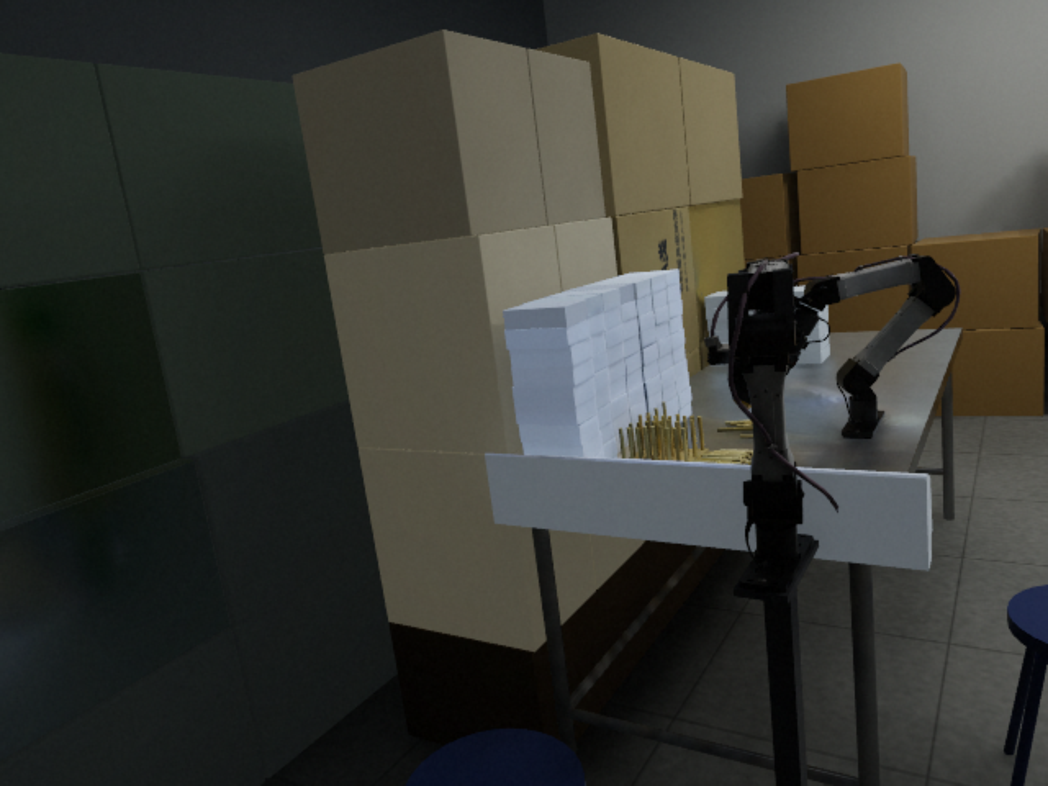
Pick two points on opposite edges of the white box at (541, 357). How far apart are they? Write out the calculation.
Actual size ~ 17.2 cm
Edge pixels: (510, 361), (592, 351)
Size in pixels = sqrt((592 - 510)**2 + (361 - 351)**2) = 83 px
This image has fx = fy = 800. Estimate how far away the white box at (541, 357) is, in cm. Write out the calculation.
Distance = focal length * actual size / size in pixels = 800 * 17.2 / 83 = 165.8 cm
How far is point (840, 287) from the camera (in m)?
1.824
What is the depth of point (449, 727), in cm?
208.7
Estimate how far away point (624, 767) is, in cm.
194.6
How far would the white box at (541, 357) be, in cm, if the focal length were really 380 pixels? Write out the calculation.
Distance = focal length * actual size / size in pixels = 380 * 17.2 / 83 = 78.7 cm
